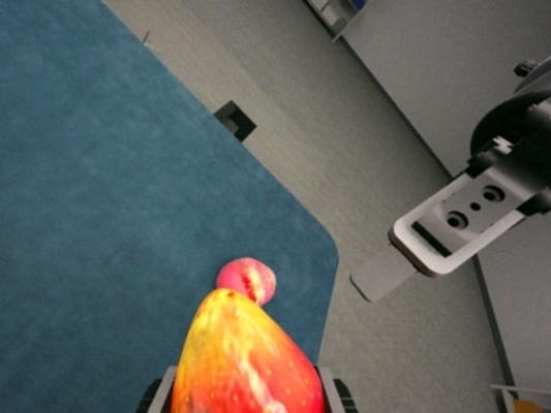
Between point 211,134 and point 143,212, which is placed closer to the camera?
point 143,212

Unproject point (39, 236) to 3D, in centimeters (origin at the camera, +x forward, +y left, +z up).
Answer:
(23.8, 24.9, -3.2)

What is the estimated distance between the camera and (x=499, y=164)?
3.50 inches

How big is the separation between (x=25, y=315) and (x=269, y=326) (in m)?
0.256

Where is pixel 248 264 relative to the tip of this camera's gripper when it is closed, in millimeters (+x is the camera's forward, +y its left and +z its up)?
(201, 23, 12)

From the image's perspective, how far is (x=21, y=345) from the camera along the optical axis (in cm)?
20.2

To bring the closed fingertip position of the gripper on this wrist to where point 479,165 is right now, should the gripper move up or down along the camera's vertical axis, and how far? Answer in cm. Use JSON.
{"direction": "up", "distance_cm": 10.4}

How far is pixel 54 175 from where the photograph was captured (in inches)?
10.50

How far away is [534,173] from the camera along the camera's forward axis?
8.4cm

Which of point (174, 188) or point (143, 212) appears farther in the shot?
point (174, 188)

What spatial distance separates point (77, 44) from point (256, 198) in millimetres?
372

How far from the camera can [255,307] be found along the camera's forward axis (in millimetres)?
116

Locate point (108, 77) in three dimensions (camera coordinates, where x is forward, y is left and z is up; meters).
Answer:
(0.361, 0.263, 0.201)

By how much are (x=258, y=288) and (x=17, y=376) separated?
0.236m

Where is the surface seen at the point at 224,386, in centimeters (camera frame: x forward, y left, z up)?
(9.1, 2.0, -6.8)

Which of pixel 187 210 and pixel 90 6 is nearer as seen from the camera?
pixel 187 210

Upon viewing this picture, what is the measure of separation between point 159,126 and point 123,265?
0.759 feet

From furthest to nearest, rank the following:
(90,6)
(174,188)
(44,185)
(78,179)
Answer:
1. (90,6)
2. (174,188)
3. (78,179)
4. (44,185)

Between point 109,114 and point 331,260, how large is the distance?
0.487m

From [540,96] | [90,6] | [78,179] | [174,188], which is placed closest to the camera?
[540,96]

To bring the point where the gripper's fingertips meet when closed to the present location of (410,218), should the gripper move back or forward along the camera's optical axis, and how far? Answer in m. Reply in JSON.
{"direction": "back", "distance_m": 0.031}

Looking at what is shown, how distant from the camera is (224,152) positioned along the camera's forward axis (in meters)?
0.463

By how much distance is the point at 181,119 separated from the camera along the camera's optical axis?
1.395 feet

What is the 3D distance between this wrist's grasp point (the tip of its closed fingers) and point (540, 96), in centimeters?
20.6

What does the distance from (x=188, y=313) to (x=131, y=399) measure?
3.81 inches

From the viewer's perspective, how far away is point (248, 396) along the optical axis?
0.089 m

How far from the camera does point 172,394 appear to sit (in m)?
0.103
